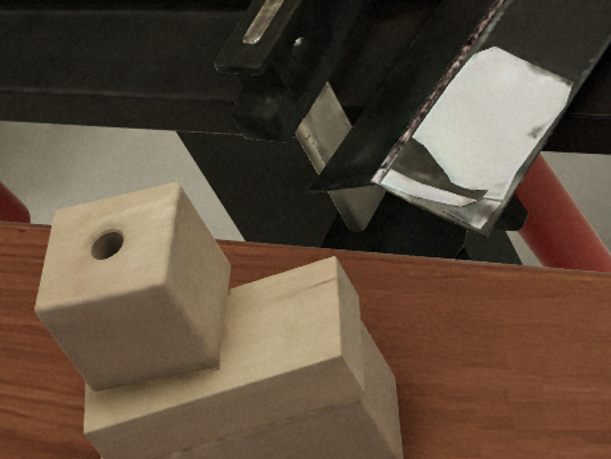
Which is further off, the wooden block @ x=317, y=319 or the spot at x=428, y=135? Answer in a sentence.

Checking the wooden block @ x=317, y=319 against the spot at x=428, y=135, the farther from the camera turns out to be the spot at x=428, y=135.

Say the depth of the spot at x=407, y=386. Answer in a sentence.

The image puts the spot at x=407, y=386 at a depth of 520 mm.

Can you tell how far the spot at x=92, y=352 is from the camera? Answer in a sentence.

Judging by eye, the spot at x=92, y=352 is 483 mm from the camera.

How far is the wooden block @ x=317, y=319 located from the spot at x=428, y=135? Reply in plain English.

Straight-line distance, the wooden block @ x=317, y=319 to the spot at x=428, y=135: 146 mm.

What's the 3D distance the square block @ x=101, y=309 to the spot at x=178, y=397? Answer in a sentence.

The 3D distance between the square block @ x=101, y=309 and the spot at x=178, y=397 comes to 27 mm.

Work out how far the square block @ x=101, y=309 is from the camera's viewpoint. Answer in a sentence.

Seen from the camera, the square block @ x=101, y=309 lies at a depth of 473 mm.

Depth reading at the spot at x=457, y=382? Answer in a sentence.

The z-distance from the camera to the spot at x=457, y=382 is 515 mm.

